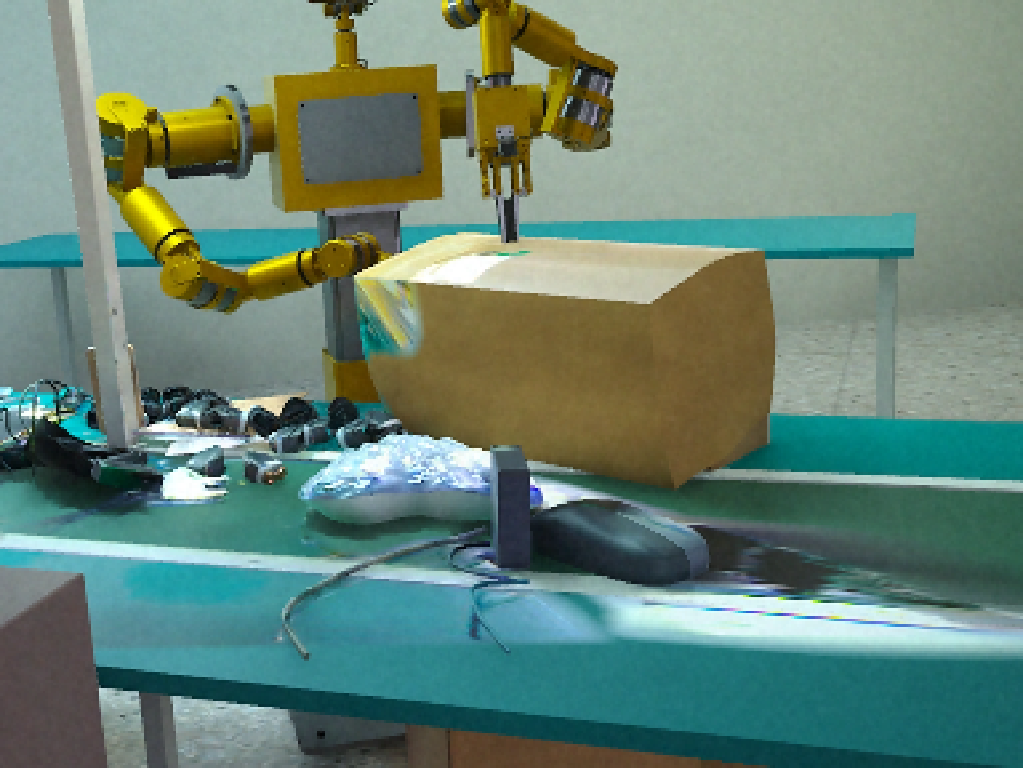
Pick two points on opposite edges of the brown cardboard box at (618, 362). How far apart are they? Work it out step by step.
Real span ≈ 63.1 cm
Endpoints: (362, 348), (774, 372)
Span in the image = √((774 - 362)² + (372 - 348)²) = 413 px
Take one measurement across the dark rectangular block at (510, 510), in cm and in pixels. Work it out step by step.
Real span ≈ 15.2 cm
Endpoints: (510, 446), (510, 568)
Span in the image = 568 - 446 = 122 px
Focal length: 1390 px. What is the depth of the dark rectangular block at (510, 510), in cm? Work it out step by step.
Depth = focal length · real span / span in the image = 1390 · 15.2 / 122 = 173.2 cm
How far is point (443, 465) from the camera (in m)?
1.850
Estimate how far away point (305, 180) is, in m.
2.585
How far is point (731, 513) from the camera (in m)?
1.786
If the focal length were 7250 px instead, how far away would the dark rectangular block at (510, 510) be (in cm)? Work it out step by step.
Depth = focal length · real span / span in the image = 7250 · 15.2 / 122 = 903.3 cm
